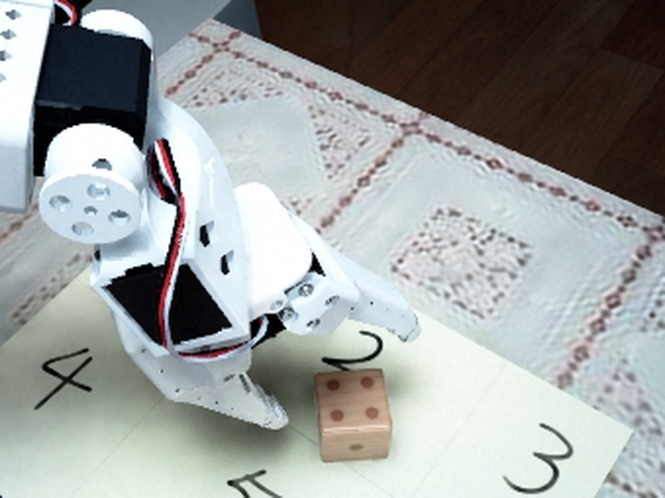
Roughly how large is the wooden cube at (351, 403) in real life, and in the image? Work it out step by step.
Physical size ≈ 3.8 cm
Edge pixels: (349, 371), (356, 460)
Size in pixels = √((356 - 349)² + (460 - 371)²) = 89 px
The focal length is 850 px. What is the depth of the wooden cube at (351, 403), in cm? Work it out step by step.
Depth = focal length · physical size / size in pixels = 850 · 3.8 / 89 = 36.3 cm
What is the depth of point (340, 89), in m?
0.517
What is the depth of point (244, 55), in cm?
54.6
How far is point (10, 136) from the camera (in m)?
0.192
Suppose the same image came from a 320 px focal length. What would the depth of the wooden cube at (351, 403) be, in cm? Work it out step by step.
Depth = focal length · physical size / size in pixels = 320 · 3.8 / 89 = 13.7 cm
